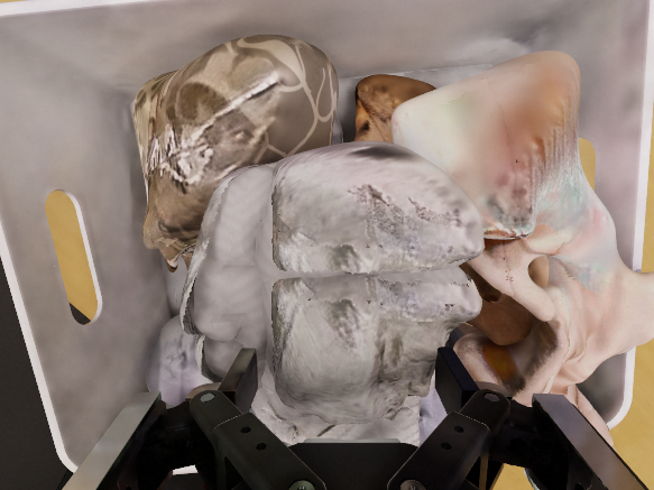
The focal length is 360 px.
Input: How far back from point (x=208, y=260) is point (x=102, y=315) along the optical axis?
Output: 10.9 centimetres
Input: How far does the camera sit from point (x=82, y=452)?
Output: 25.3 centimetres
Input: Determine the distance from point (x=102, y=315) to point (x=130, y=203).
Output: 10.7 centimetres
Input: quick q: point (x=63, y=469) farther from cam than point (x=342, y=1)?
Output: yes
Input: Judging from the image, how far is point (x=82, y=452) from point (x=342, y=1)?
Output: 33.9 centimetres
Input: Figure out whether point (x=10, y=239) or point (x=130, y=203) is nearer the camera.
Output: point (x=10, y=239)
